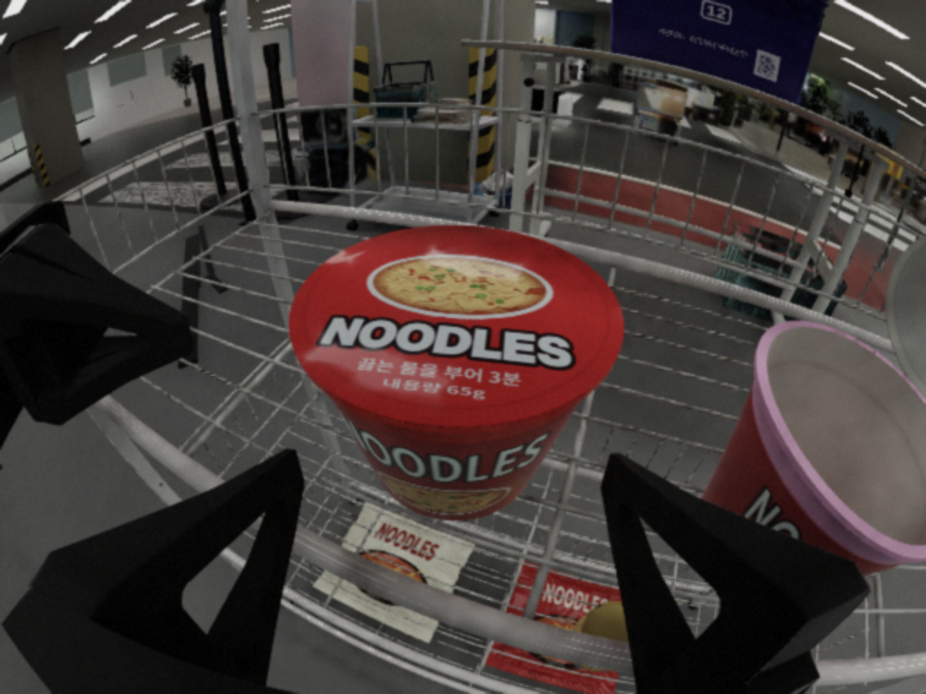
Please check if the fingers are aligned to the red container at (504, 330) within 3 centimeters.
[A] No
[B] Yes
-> A
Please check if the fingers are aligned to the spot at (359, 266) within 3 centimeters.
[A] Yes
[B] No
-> B
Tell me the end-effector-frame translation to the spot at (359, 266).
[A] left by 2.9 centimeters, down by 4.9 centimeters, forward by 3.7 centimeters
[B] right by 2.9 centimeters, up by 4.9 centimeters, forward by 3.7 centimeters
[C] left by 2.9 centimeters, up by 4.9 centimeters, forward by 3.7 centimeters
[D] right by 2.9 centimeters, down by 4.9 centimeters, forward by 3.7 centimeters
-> C
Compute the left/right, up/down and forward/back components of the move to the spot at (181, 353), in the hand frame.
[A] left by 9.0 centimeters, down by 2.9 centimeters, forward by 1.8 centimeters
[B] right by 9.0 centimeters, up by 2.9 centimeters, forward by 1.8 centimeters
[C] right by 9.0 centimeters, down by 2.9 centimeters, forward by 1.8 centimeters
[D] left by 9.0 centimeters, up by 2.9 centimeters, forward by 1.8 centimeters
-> D
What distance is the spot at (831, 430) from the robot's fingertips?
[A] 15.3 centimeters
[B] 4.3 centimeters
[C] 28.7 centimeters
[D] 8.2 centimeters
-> A
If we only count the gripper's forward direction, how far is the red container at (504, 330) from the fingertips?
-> 0.6 centimeters
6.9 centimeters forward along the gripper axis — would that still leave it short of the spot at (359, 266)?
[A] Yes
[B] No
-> B
